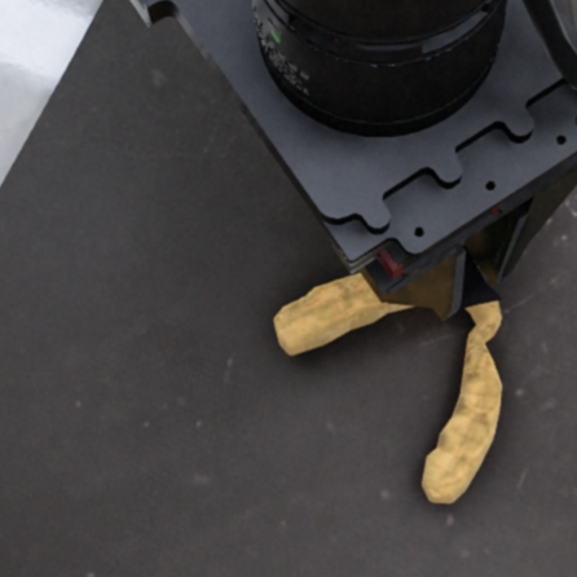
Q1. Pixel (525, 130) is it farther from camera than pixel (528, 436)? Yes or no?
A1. no

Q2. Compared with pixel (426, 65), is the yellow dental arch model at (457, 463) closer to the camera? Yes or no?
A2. no

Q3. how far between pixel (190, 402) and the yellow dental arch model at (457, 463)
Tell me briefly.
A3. I'd say 7.7 cm.

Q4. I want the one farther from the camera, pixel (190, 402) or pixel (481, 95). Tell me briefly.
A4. I think pixel (190, 402).

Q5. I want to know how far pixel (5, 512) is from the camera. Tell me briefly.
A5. I'd say 58.7 cm.

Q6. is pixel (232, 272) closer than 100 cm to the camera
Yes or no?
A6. yes

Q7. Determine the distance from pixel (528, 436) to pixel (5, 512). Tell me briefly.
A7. Somewhere around 14.6 cm.

